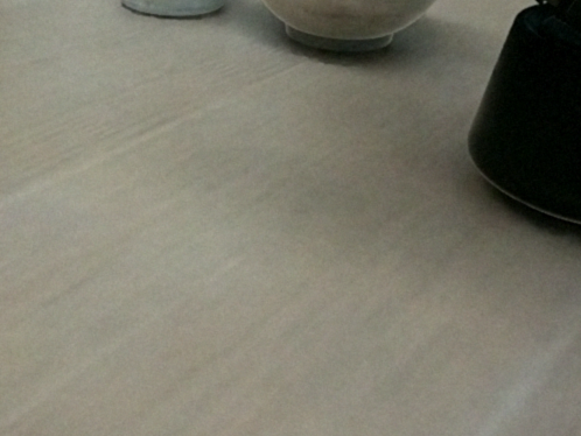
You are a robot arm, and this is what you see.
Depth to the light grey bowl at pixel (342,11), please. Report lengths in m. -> 0.462 m
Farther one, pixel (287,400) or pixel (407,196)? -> pixel (407,196)
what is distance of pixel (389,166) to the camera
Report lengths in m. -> 0.377 m
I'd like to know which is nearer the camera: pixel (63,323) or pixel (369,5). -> pixel (63,323)
